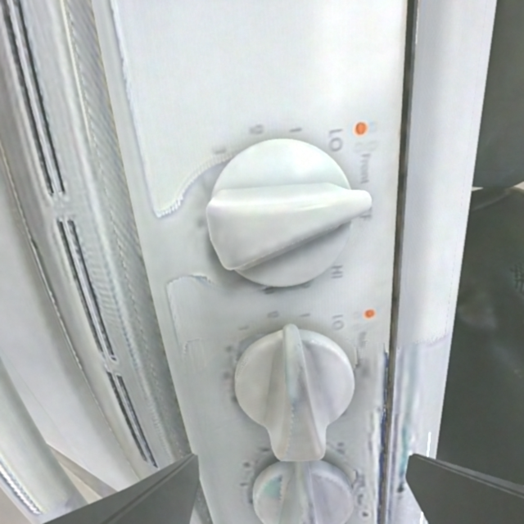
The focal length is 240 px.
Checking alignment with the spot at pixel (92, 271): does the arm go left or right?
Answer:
left
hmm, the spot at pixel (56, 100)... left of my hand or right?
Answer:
left
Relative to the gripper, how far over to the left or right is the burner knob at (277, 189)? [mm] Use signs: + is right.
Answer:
-10
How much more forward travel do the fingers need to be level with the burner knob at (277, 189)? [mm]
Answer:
12
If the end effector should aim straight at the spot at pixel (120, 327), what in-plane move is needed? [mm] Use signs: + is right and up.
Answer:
[-86, 30]
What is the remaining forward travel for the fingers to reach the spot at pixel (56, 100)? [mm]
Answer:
43
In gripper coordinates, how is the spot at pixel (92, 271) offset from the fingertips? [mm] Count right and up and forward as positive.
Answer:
[-98, 58, 47]
